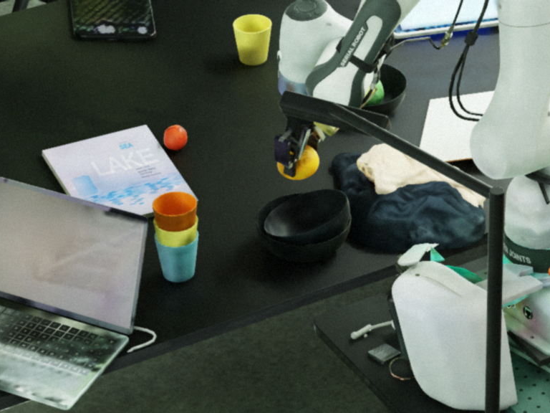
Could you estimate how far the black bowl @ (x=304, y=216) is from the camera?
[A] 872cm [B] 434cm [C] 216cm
B
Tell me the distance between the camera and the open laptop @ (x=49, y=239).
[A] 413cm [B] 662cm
A
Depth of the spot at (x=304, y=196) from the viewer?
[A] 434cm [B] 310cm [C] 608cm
A
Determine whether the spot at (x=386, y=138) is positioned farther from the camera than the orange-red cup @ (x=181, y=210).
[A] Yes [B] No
B
